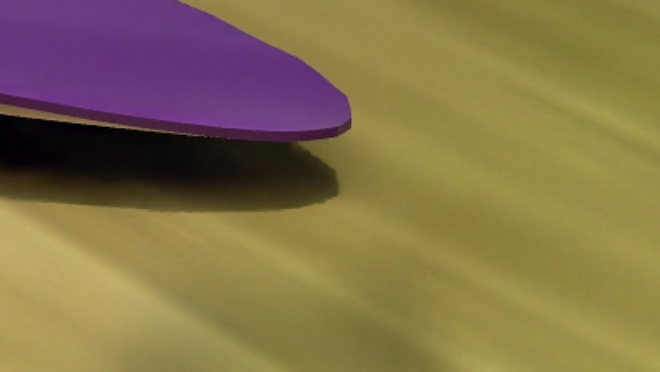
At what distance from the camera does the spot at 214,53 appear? Roughly 0.376 m.
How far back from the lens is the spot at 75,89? Roughly 0.372 m.
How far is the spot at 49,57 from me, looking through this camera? Roughly 0.381 m.
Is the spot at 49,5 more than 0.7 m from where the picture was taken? Nope.
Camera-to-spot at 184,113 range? Roughly 0.361 m.
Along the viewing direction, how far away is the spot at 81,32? Roughly 0.385 m.
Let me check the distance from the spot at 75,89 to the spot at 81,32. Roughly 0.016 m.
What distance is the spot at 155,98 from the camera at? Roughly 0.367 m.
